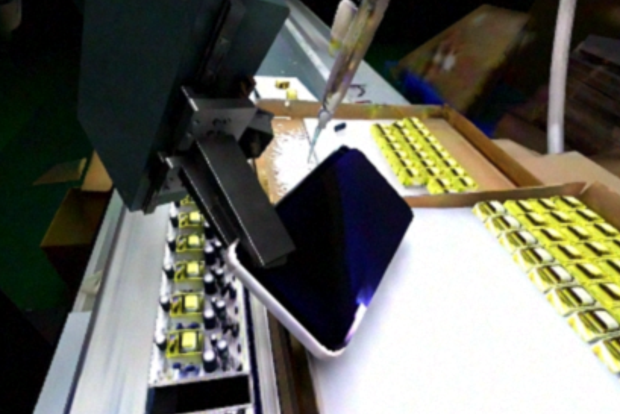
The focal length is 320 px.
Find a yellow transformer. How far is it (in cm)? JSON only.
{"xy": [617, 264], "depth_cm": 26.2}
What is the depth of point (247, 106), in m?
0.159
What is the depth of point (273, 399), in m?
0.223
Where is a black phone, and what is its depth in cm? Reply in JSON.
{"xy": [350, 203], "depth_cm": 22.0}
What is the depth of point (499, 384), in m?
0.196
